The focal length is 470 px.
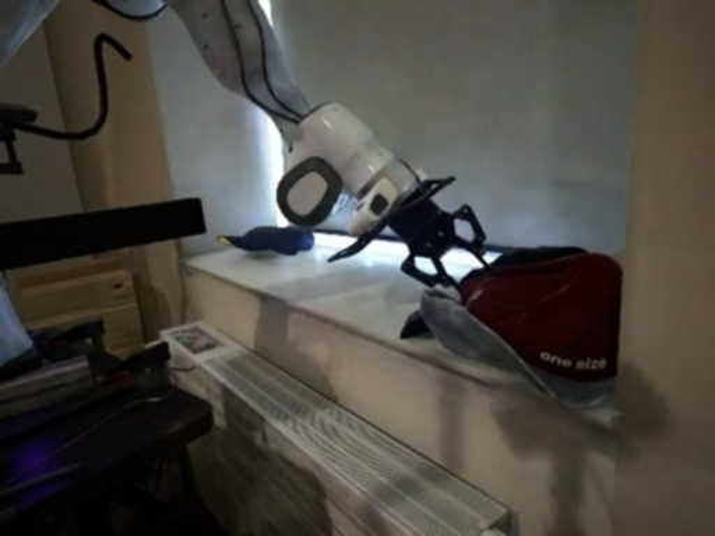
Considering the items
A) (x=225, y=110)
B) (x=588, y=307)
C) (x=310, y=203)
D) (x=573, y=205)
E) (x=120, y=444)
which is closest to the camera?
(x=588, y=307)

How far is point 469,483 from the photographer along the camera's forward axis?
622 mm

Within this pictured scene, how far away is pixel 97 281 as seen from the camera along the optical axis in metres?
1.588

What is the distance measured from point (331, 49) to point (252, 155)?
16.52 inches

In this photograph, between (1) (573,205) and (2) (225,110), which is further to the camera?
(2) (225,110)

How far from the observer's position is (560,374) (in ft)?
1.634

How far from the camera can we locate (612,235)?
830mm

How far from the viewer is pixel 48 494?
0.452 meters

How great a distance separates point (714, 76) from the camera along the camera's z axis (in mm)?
344

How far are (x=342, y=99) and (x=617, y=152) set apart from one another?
28.59 inches

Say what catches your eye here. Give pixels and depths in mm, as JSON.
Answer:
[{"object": "navy cap", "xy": [288, 236], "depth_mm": 1356}]

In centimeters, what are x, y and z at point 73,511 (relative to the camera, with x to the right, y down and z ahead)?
(-42.9, 36.8, 71.0)

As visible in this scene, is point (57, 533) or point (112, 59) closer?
point (57, 533)

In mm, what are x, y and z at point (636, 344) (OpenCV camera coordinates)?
(253, 69, 426)

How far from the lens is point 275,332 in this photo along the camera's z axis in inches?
39.85

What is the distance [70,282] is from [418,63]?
1339 millimetres

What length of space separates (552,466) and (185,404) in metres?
0.449

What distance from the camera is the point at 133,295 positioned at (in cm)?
166.5
